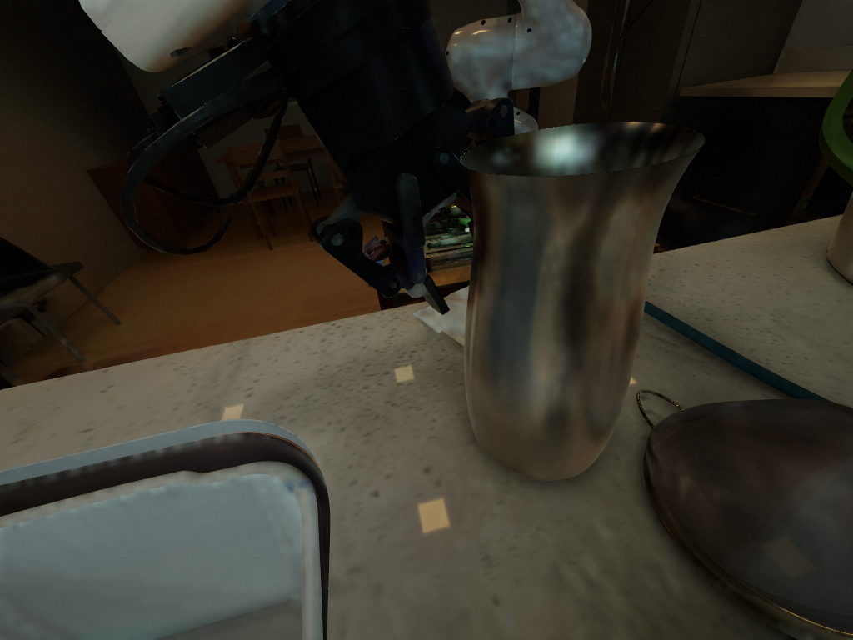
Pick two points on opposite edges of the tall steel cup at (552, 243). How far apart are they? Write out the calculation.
Actual size ≈ 16.8 cm
Edges: (488, 453), (590, 123)
Size in the image = √((590 − 488)² + (453 − 123)²) = 345 px
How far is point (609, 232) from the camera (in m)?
0.101
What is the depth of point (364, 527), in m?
0.173
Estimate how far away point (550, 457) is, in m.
0.161
